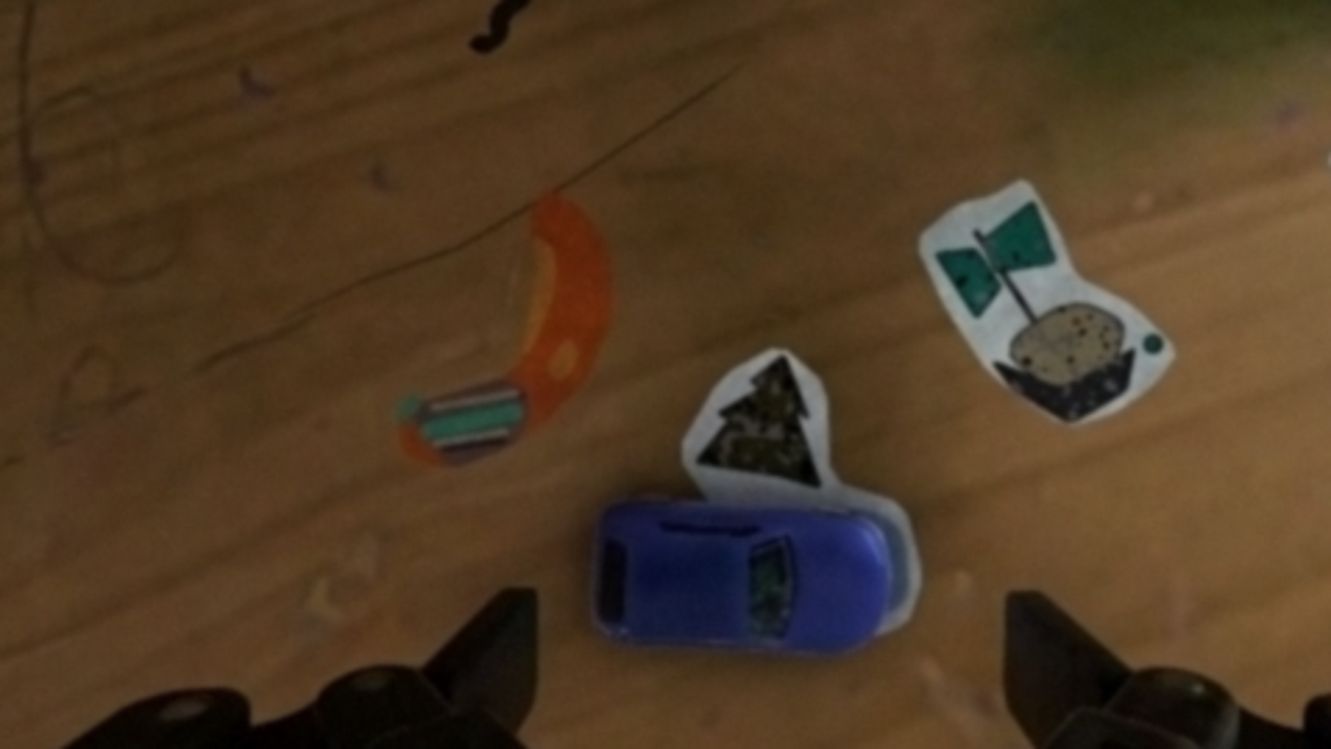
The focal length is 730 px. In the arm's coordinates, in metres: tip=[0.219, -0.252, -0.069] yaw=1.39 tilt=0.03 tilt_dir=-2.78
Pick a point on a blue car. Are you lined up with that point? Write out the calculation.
Blue car: at (666, 583)
Spot straight below the gripper: (776, 589)
Error right in the image ≈ -0.023 m
Error up in the image ≈ 0.002 m
Image right, in the arm's axes = (cos(yaw), sin(yaw)) = (cos(1.39), sin(1.39)) = (0.180, 0.984)
Image up, in the arm's axes = (-sin(yaw), cos(yaw)) = (-0.984, 0.180)
Move = error right * image right + error up * image up = -0.023 * (0.180, 0.984) + 0.002 * (-0.984, 0.180) = (-0.006, -0.022) m
Goal = tip + move = (0.219, -0.252) + (-0.006, -0.022) = (0.213, -0.274) m
Distance to move = sqrt((-0.006)^2 + (-0.022)^2) = 0.023 m
Lined up (within 0.02 m)? 0.023 >= 0.02, so no
